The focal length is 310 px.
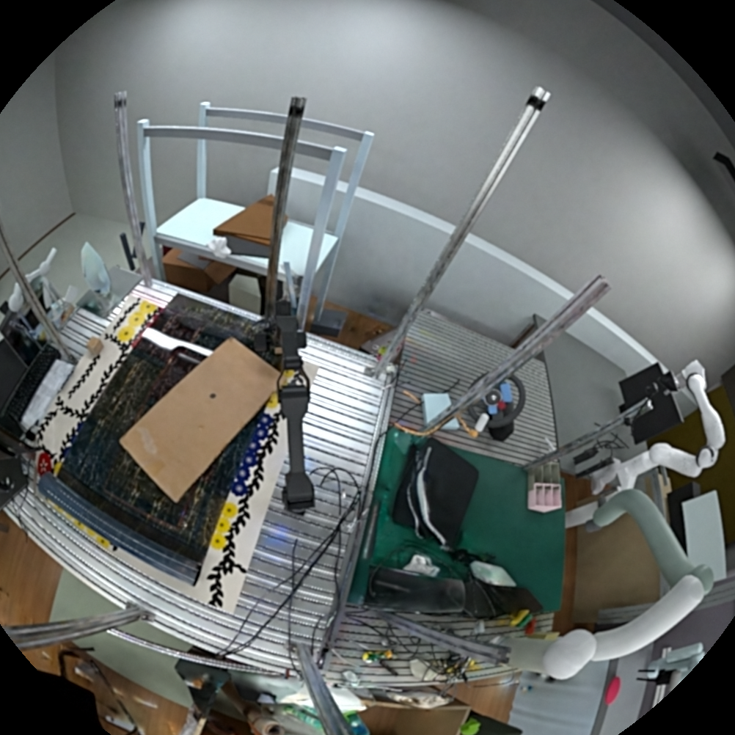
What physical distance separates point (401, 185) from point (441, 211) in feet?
1.026

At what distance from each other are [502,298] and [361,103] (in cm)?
161.7

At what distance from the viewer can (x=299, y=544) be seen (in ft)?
2.606

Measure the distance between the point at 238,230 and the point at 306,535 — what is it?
54.71 inches

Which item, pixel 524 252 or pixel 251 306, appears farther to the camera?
pixel 524 252

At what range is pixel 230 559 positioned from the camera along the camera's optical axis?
697 mm

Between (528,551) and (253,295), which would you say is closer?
(528,551)

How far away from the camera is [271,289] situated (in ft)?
3.402

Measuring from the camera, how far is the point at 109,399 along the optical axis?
0.809m

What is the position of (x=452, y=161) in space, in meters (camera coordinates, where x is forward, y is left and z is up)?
(1.537, -0.521, 1.259)

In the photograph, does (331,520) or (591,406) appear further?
(591,406)

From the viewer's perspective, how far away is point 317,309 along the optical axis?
6.772 ft

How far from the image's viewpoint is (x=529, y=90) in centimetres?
104.2

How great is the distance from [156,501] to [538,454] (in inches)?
62.14

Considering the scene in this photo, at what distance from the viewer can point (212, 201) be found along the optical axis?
1520 millimetres

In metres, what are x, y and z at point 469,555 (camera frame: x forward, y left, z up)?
(0.916, -0.369, -0.674)

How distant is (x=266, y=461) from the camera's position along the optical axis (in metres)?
0.902
